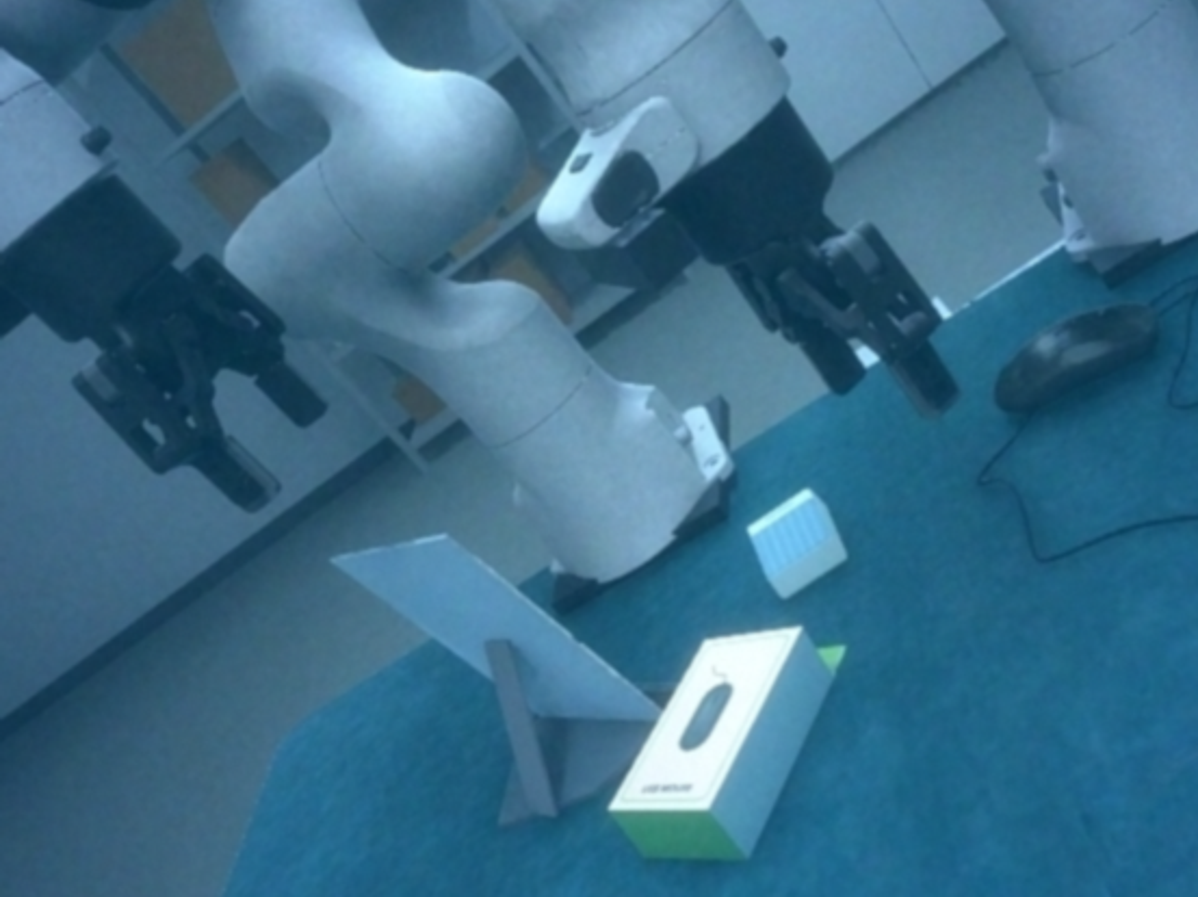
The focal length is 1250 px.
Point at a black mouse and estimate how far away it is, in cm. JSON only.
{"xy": [1077, 354], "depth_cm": 79.4}
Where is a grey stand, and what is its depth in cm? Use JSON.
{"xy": [555, 683], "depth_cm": 84.7}
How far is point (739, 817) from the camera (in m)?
0.670
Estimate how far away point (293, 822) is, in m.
1.067
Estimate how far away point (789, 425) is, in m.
1.054
